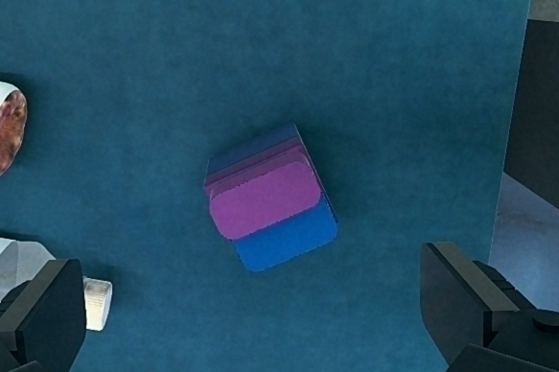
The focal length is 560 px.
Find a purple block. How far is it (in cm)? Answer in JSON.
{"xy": [250, 210], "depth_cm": 31.7}
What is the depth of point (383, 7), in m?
0.367
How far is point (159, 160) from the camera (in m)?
0.393
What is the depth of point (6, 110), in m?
0.337
